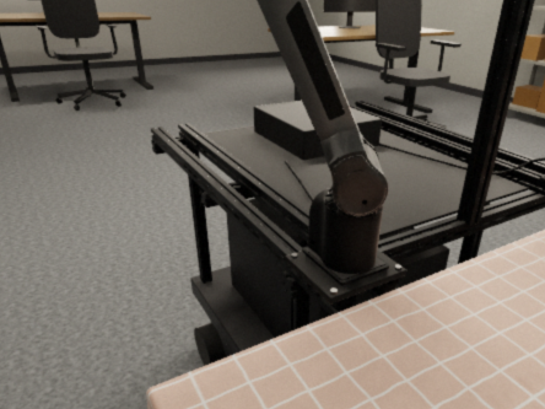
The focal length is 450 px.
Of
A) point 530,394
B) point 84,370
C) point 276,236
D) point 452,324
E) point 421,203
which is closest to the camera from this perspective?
point 530,394

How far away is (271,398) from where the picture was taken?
40.5 cm

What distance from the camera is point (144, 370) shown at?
1425 mm

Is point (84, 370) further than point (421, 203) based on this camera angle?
Yes

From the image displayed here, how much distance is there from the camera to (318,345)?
465 millimetres

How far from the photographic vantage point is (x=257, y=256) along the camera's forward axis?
3.811 ft

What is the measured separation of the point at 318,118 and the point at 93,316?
1.475m

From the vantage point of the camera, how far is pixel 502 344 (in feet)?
1.499

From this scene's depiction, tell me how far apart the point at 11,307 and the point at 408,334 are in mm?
1709

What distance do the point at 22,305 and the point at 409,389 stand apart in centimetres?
173.1

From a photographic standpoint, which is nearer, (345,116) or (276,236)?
(345,116)

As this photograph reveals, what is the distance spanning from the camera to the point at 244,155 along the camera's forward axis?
107.7 cm

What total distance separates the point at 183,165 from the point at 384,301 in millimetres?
615

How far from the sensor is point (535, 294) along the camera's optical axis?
0.535m

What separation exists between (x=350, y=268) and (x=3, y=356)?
1432 millimetres

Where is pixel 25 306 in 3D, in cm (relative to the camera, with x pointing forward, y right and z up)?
(174.1, -92.9, -38.9)

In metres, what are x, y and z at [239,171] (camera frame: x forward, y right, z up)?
(0.919, -0.064, 0.066)

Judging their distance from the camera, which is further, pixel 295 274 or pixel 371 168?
pixel 295 274

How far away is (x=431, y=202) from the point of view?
32.86 inches

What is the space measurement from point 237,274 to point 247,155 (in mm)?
420

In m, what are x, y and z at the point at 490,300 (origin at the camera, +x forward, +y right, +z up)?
(0.527, 0.272, -0.119)

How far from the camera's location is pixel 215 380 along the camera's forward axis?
42.8cm

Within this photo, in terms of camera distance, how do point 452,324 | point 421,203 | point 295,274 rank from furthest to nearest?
point 421,203, point 295,274, point 452,324
